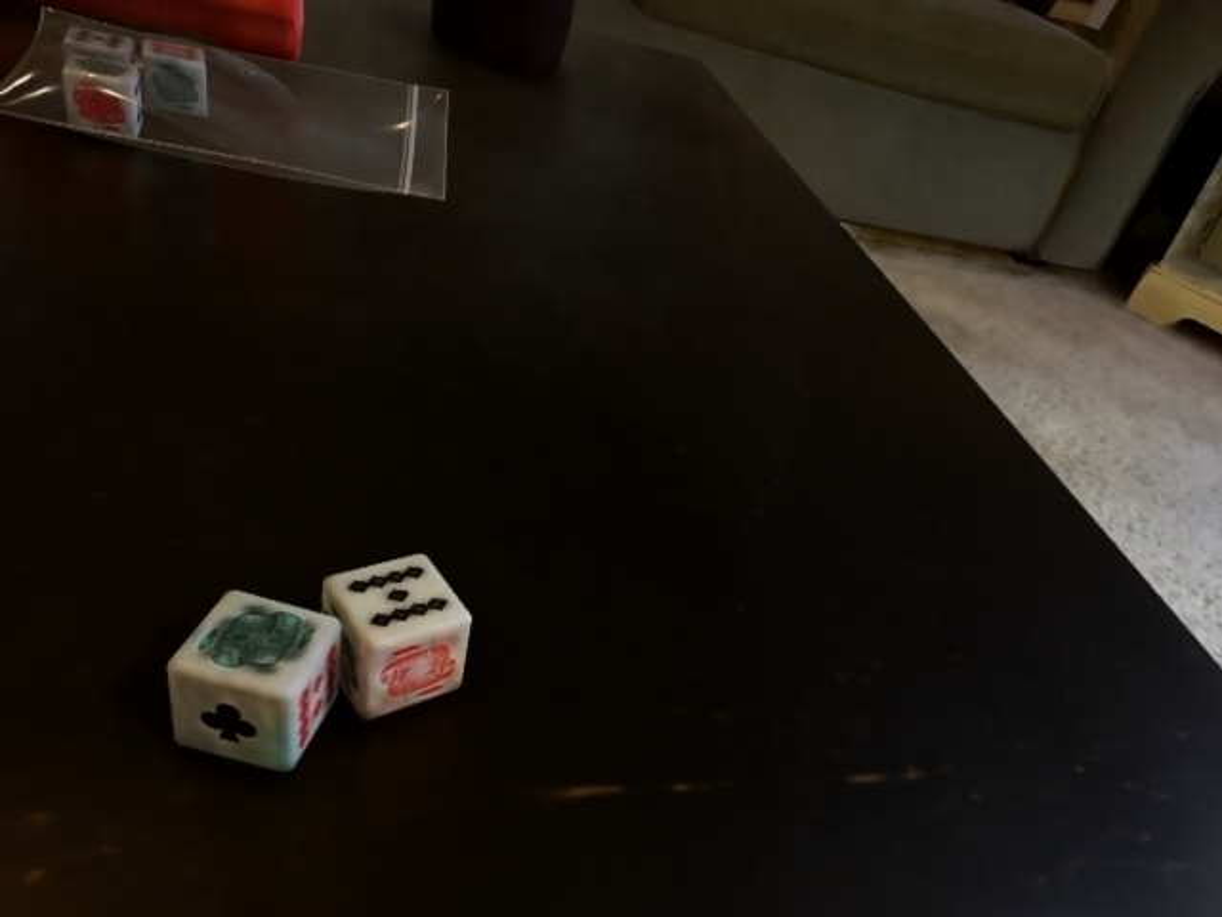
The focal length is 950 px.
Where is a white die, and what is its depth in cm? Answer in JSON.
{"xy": [239, 688], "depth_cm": 11.8}
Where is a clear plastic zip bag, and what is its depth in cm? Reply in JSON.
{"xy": [392, 151], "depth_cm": 28.9}
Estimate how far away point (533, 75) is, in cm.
44.2
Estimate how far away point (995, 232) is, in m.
1.694
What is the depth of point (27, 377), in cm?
17.7
